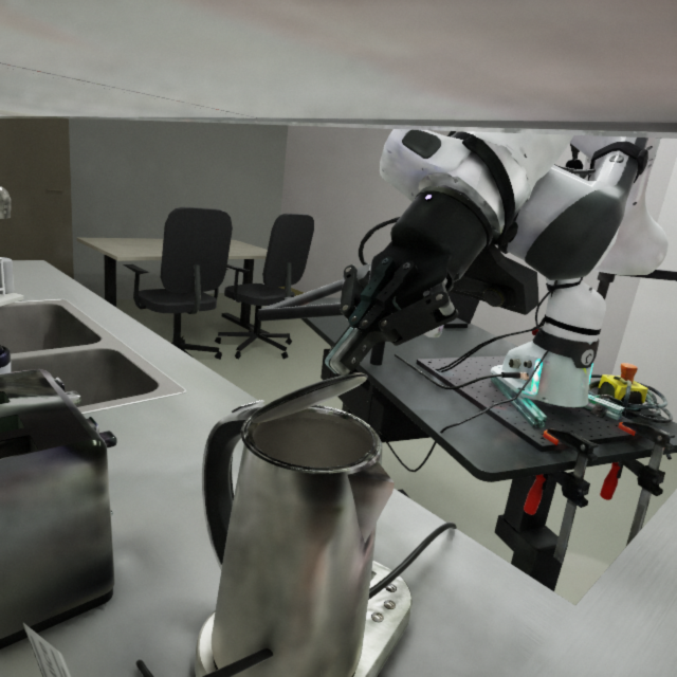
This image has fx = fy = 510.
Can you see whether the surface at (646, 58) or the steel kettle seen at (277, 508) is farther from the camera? The steel kettle seen at (277, 508)
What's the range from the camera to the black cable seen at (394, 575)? ~56.0 cm
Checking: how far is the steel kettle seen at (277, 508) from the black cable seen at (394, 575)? ~24.4 cm
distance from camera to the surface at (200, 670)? ~45.8 cm
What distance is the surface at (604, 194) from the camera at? ~48.9 cm
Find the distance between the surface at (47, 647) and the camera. ~32.8 cm
